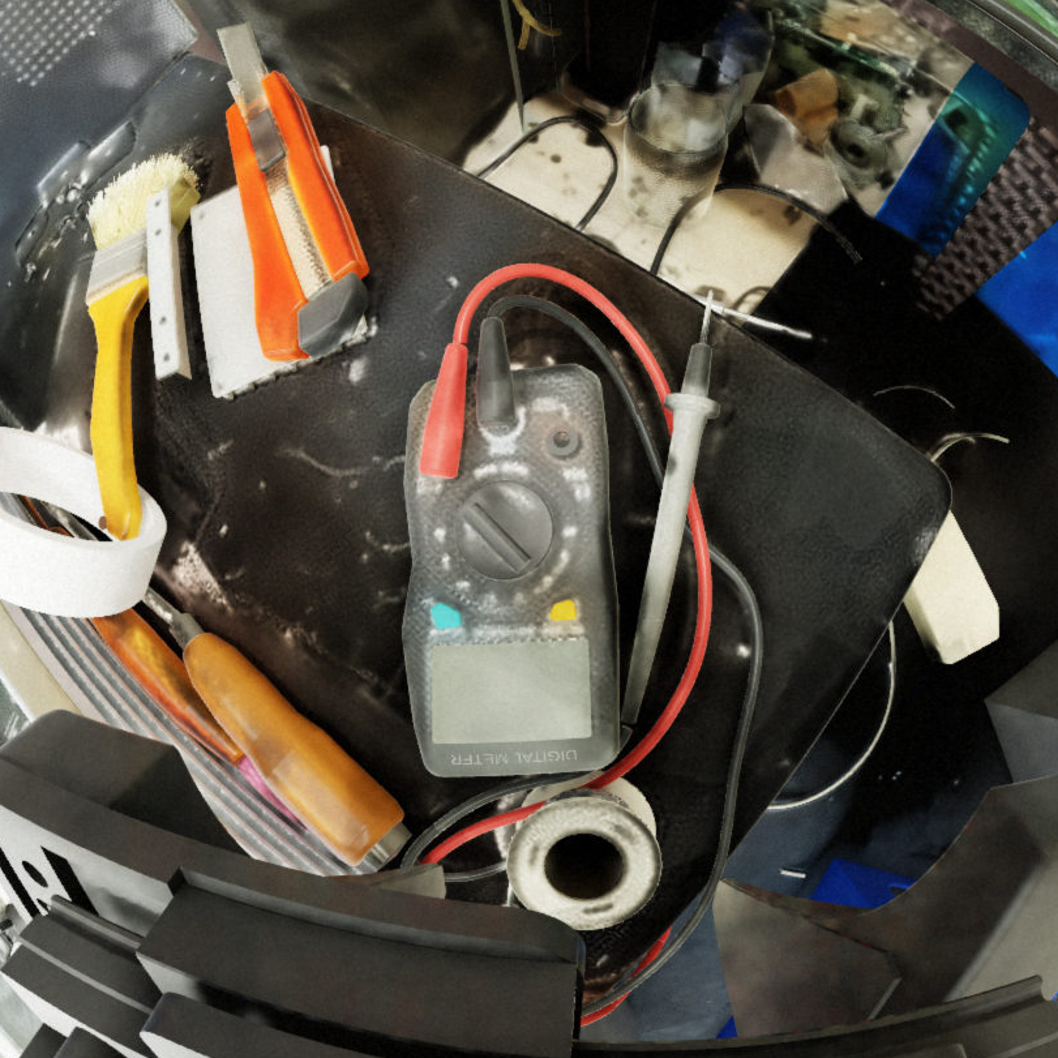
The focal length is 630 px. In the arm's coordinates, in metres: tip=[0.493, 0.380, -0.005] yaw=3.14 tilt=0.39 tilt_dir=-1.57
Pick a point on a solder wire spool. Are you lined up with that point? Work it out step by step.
Solder wire spool: pixel (639, 872)
Spot straight below the gripper: (584, 814)
Offset right in the picture ≈ 0.017 m
Offset up in the picture ≈ -0.007 m
Picture right, in the arm's axes = (cos(yaw), sin(yaw)) = (cos(3.14), sin(3.14)) = (-1.000, 0.002)
Picture up, in the arm's axes = (-sin(yaw), cos(yaw)) = (-0.002, -1.000)
Move = offset right * picture right + offset up * picture up = 0.017 * (-1.000, 0.002) + (-0.007) * (-0.002, -1.000) = (-0.017, 0.007) m
New position = tip + move = (0.493, 0.380) + (-0.017, 0.007) = (0.476, 0.387) m
Distance to move = sqrt((-0.017)^2 + 0.007^2) = 0.018 m
Lined up (within 0.02 m)? 0.018 < 0.02, so yes
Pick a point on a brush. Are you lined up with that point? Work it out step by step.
Brush: pixel (120, 295)
Spot straight below the gripper: (584, 814)
Offset right in the picture ≈ -0.196 m
Offset up in the picture ≈ 0.175 m
Picture right, in the arm's axes = (cos(yaw), sin(yaw)) = (cos(3.14), sin(3.14)) = (-1.000, 0.002)
Picture up, in the arm's axes = (-sin(yaw), cos(yaw)) = (-0.002, -1.000)
Move = offset right * picture right + offset up * picture up = -0.196 * (-1.000, 0.002) + 0.175 * (-0.002, -1.000) = (0.196, -0.175) m
New position = tip + move = (0.493, 0.380) + (0.196, -0.175) = (0.689, 0.205) m
Distance to move = sqrt(0.196^2 + (-0.175)^2) = 0.263 m
Lined up (within 0.02 m)? 0.263 >= 0.02, so no
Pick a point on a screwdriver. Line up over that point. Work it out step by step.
Screwdriver: pixel (343, 822)
Spot straight below the gripper: (584, 814)
Offset right in the picture ≈ -0.072 m
Offset up in the picture ≈ -0.001 m
Picture right, in the arm's axes = (cos(yaw), sin(yaw)) = (cos(3.14), sin(3.14)) = (-1.000, 0.002)
Picture up, in the arm's axes = (-sin(yaw), cos(yaw)) = (-0.002, -1.000)
Move = offset right * picture right + offset up * picture up = -0.072 * (-1.000, 0.002) + (-0.001) * (-0.002, -1.000) = (0.072, 0.001) m
New position = tip + move = (0.493, 0.380) + (0.072, 0.001) = (0.565, 0.381) m
Distance to move = sqrt(0.072^2 + 0.001^2) = 0.072 m
Lined up before the move (within 0.02 m)? 0.072 >= 0.02, so no
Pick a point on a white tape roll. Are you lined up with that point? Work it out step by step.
White tape roll: pixel (65, 475)
Spot straight below the gripper: (584, 814)
Offset right in the picture ≈ -0.207 m
Offset up in the picture ≈ 0.100 m
Picture right, in the arm's axes = (cos(yaw), sin(yaw)) = (cos(3.14), sin(3.14)) = (-1.000, 0.002)
Picture up, in the arm's axes = (-sin(yaw), cos(yaw)) = (-0.002, -1.000)
Move = offset right * picture right + offset up * picture up = -0.207 * (-1.000, 0.002) + 0.100 * (-0.002, -1.000) = (0.207, -0.100) m
New position = tip + move = (0.493, 0.380) + (0.207, -0.100) = (0.700, 0.280) m
Distance to move = sqrt(0.207^2 + (-0.100)^2) = 0.230 m
Lined up (within 0.02 m)? 0.230 >= 0.02, so no
